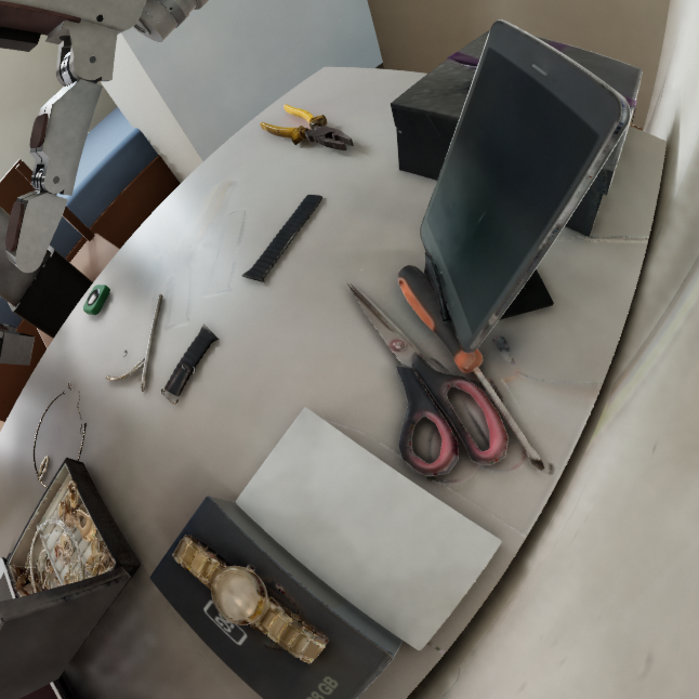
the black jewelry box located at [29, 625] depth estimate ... 14.9 cm
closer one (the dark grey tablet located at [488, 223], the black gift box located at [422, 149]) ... the dark grey tablet
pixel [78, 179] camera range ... 150.3 cm
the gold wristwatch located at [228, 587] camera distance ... 20.7 cm
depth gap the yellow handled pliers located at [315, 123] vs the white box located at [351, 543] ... 26.1 cm
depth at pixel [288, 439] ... 28.6 cm
